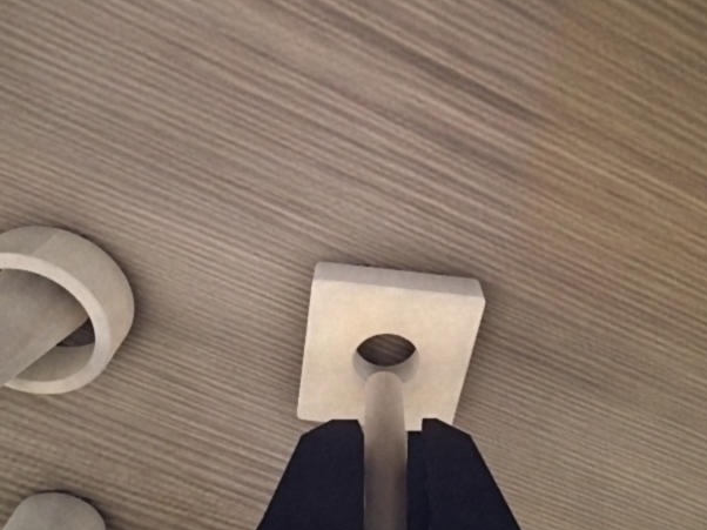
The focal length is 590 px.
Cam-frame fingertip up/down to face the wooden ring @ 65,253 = up
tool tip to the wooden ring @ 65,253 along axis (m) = 0.038
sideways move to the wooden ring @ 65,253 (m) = left by 0.076
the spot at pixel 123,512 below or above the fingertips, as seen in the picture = below
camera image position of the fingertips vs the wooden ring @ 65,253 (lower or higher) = lower
